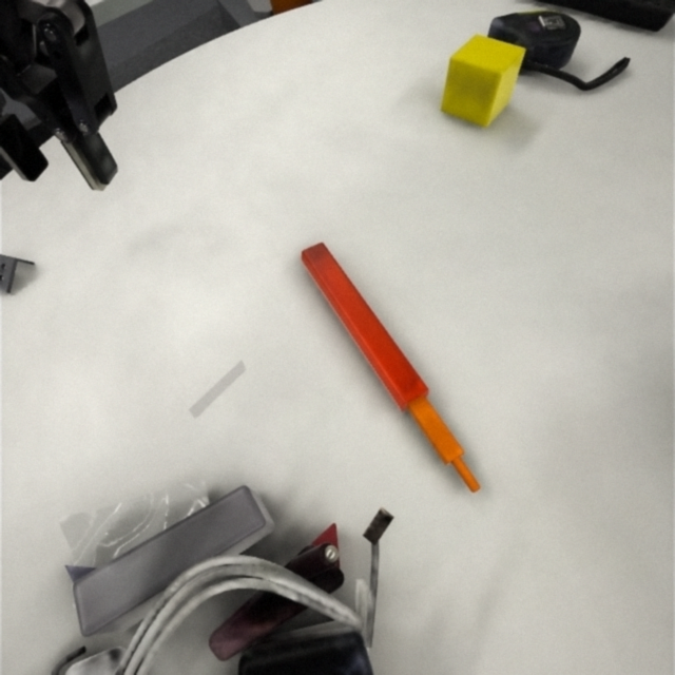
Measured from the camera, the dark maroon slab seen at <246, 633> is 17.3 cm away.
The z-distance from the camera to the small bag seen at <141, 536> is 21.9 cm.
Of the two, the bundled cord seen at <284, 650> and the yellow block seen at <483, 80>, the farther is the yellow block.
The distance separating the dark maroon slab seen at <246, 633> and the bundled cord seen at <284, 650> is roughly 2.3 cm.
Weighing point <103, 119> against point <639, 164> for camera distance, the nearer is point <103, 119>.
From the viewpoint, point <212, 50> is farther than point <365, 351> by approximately 22.0 cm.
